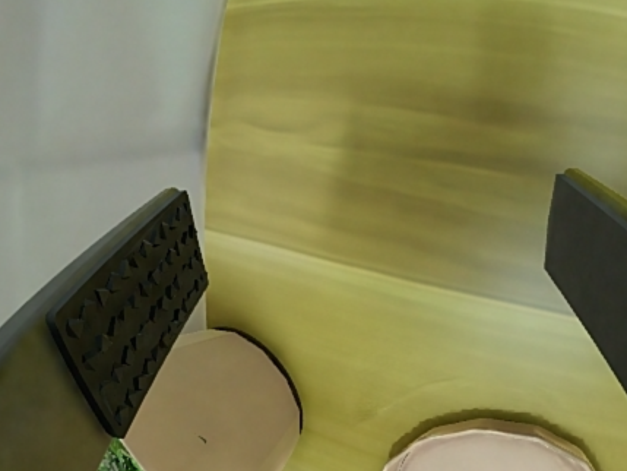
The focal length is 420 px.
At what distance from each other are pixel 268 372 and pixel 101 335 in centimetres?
19.8

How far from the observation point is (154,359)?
7.3cm

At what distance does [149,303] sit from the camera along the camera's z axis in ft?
0.244

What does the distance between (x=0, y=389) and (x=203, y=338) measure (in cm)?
21.3

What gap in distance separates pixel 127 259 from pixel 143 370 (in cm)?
2.0

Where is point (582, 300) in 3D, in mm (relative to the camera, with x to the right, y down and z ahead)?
(51, 13, 68)

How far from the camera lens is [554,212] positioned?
0.080m

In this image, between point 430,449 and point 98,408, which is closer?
point 98,408

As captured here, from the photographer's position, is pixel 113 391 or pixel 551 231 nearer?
pixel 113 391

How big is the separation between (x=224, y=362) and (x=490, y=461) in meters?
0.160

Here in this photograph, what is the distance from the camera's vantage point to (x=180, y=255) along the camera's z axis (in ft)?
0.284

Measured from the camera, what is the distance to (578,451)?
0.161 metres

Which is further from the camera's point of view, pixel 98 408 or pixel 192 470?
pixel 192 470

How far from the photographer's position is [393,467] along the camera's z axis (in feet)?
0.714

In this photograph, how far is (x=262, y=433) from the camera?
8.22 inches

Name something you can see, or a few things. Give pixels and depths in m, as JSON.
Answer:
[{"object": "pink pot", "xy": [211, 465], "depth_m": 0.169}]

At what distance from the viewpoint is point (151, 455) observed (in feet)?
0.490

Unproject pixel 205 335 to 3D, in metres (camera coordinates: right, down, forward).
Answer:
(-0.070, 0.062, 0.254)
